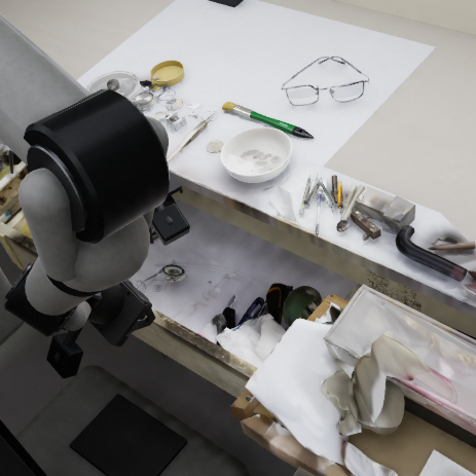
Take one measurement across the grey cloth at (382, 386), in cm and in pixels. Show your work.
True size ≈ 8.5 cm
Edge pixels: (365, 354), (401, 421)
Size in the image = sqrt((401 - 365)^2 + (421 - 354)^2) = 76 px
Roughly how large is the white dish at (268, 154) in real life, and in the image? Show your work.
True size ≈ 10.6 cm
Edge pixels: (220, 155), (291, 155)
Size in the image = 291 - 220 = 71 px
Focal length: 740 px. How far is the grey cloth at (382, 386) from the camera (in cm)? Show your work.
Distance = focal length * true size / size in the image = 740 * 8.5 / 76 = 82.8 cm
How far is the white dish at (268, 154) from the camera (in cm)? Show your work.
Distance = focal length * true size / size in the image = 740 * 10.6 / 71 = 110.5 cm
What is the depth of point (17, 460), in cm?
115.3
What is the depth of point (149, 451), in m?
1.454
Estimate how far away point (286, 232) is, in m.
1.045
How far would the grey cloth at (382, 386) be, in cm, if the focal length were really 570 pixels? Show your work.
Distance = focal length * true size / size in the image = 570 * 8.5 / 76 = 63.8 cm
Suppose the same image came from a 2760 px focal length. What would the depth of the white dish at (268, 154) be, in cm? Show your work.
Distance = focal length * true size / size in the image = 2760 * 10.6 / 71 = 412.1 cm
